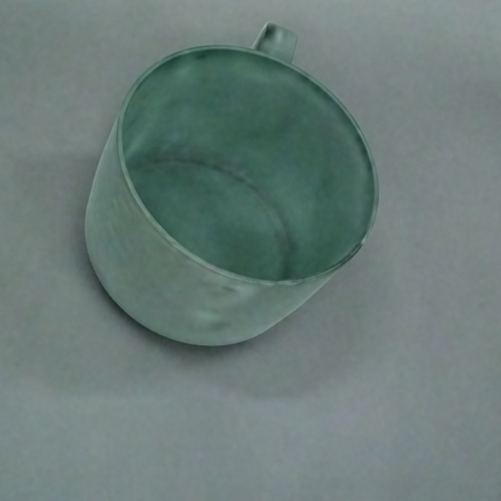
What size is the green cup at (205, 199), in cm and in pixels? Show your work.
Real size ≈ 14.1 cm
Edge pixels: (96, 274), (344, 105)
Size in the image = √((344 − 96)² + (274 − 105)²) = 300 px
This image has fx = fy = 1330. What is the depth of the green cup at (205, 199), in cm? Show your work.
Depth = focal length × real size / size in the image = 1330 × 14.1 / 300 = 62.5 cm
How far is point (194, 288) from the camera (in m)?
0.572
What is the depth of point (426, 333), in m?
0.688
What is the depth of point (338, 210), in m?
0.641
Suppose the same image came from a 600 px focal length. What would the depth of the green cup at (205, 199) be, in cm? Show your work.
Depth = focal length × real size / size in the image = 600 × 14.1 / 300 = 28.2 cm
